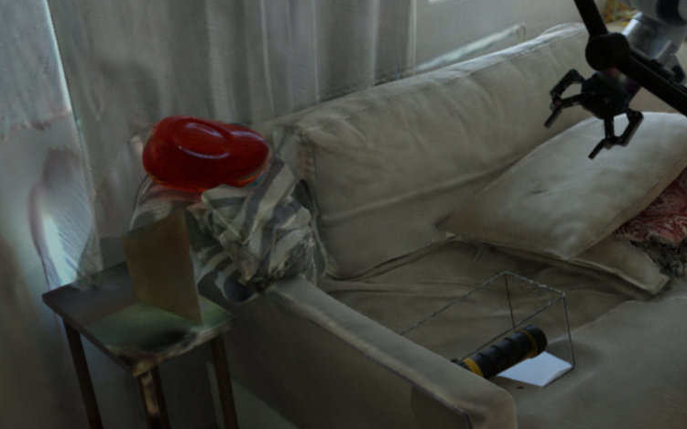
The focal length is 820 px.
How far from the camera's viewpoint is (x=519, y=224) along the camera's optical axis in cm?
158.3

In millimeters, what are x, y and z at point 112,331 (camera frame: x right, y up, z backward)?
(-381, -193, -1336)

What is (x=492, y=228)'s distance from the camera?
1633 millimetres

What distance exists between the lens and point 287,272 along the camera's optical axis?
1.36 metres

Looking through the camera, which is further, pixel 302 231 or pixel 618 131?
pixel 618 131

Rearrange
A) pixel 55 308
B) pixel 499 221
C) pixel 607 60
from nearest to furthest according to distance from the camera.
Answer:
pixel 607 60
pixel 55 308
pixel 499 221

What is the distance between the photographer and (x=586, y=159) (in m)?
1.69

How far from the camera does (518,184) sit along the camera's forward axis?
1672mm

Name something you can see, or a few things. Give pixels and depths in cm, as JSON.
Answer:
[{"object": "brown rectangular panel", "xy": [173, 291], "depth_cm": 129.1}]

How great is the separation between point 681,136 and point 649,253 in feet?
0.93

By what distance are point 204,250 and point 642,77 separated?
2.694 ft

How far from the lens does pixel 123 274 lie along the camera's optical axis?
1.52 metres

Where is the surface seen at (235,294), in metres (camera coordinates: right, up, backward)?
(-0.172, -0.128, -1.302)

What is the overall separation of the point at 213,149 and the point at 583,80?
629 mm

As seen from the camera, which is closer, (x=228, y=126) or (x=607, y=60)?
(x=607, y=60)

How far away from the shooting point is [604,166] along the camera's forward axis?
164.9cm

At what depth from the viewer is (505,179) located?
1.72 metres
